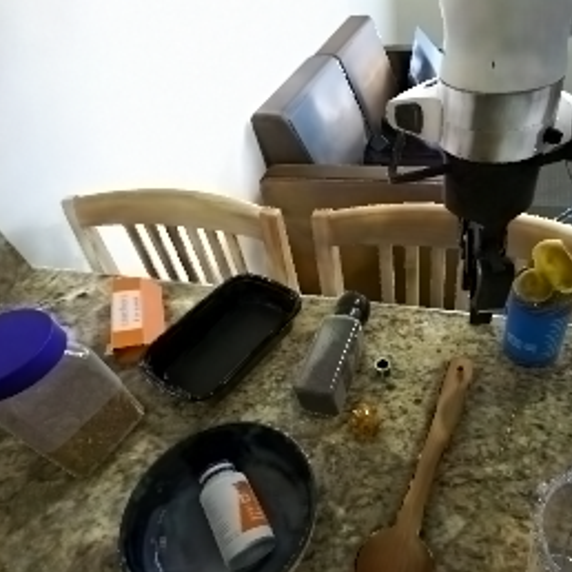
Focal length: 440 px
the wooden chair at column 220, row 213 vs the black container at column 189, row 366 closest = black container
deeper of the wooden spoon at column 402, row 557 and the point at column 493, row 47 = wooden spoon at column 402, row 557
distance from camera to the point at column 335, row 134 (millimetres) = 1823
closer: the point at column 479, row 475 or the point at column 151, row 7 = point at column 479, row 475
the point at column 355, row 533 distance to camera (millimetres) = 431
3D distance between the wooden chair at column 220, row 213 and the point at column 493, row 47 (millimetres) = 643
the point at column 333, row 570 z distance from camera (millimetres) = 411
